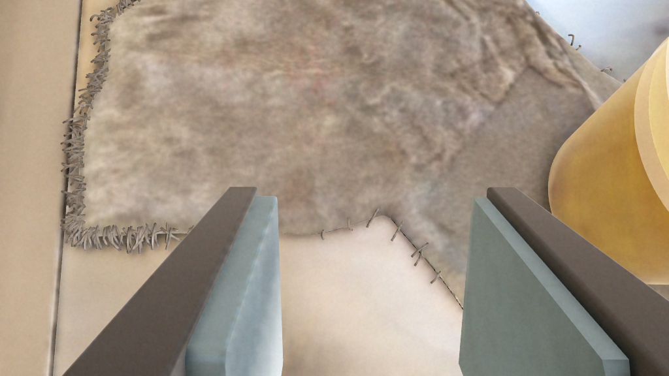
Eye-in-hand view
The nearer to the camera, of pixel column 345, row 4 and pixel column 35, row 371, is pixel column 35, row 371.
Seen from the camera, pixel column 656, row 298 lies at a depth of 1.8 inches.
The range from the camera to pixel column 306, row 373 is 8.5 inches.
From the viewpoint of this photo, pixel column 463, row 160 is 9.7 inches away.
